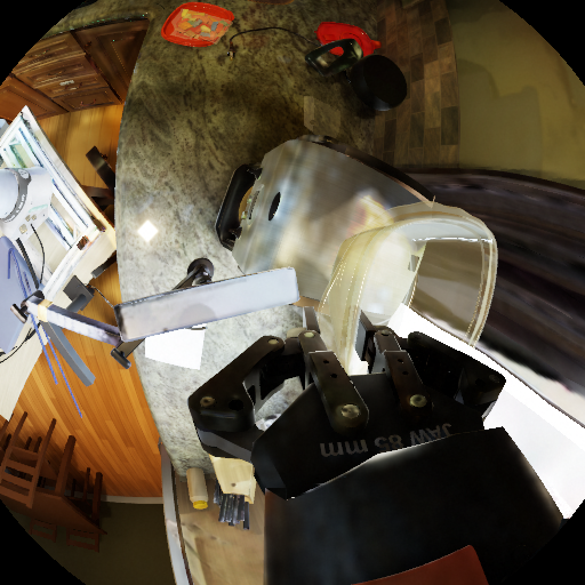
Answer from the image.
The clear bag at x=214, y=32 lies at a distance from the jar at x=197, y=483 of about 141.7 centimeters.
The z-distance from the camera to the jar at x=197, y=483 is 70.9 centimeters.
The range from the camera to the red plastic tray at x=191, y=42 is 32.0 centimeters.
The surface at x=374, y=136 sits 58.0 centimeters from the camera.
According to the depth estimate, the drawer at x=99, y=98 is 66.9 centimeters from the camera.
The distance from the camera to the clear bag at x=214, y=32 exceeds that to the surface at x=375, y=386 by 23.3 centimeters.
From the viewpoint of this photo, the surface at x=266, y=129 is 48.6 centimeters away.
